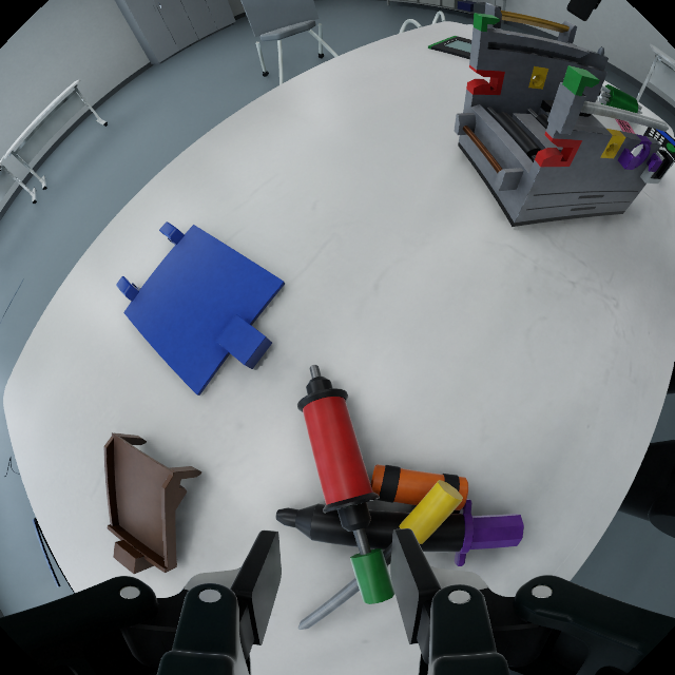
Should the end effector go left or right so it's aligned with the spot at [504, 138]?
To bring the tool in line with the spot at [504, 138], nudge it right.
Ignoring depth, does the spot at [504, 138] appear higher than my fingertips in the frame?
Yes.
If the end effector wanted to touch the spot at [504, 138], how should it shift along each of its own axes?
The TCP reaches the spot at [504, 138] after a tool-frame translation of 5.1 inches right, 9.4 inches up and 2.3 inches forward.
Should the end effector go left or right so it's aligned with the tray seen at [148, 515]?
To bring the tool in line with the tray seen at [148, 515], nudge it left.
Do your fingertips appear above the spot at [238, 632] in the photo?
Yes.
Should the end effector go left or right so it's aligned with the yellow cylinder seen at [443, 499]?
To bring the tool in line with the yellow cylinder seen at [443, 499], nudge it right.
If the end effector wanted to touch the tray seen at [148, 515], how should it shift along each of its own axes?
In the gripper's own frame, the offset from the fingertips to the tray seen at [148, 515] is 5.3 inches left, 1.7 inches down and 3.2 inches forward.
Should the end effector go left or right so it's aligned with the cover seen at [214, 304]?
To bring the tool in line with the cover seen at [214, 304], nudge it left.
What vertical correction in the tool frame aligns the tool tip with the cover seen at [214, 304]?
For the arm to point straight at the cover seen at [214, 304], its up/down shift in the gripper's frame is 4.6 inches up.
